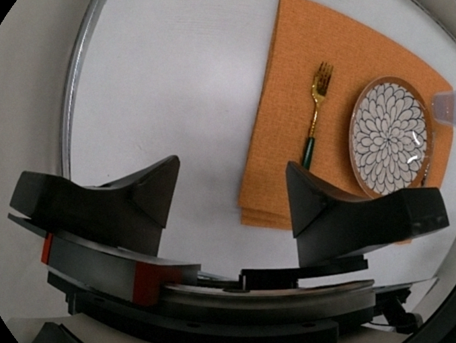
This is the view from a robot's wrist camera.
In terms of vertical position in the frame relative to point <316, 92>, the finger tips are further down.
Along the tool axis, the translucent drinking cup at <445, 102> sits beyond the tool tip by 14.1 centimeters.
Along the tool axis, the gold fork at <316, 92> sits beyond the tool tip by 14.2 centimeters.
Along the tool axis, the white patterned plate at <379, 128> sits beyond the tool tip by 11.4 centimeters.
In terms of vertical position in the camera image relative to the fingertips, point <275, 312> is further down.
